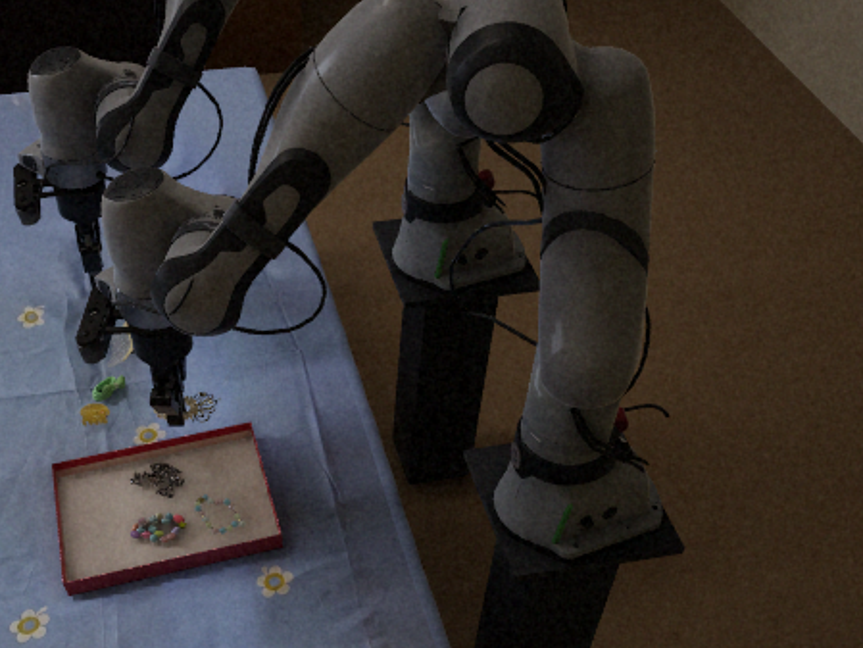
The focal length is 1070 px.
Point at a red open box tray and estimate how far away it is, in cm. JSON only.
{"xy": [98, 552], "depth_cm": 140.4}
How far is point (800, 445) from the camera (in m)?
2.270
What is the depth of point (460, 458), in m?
2.148
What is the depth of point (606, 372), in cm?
110.3
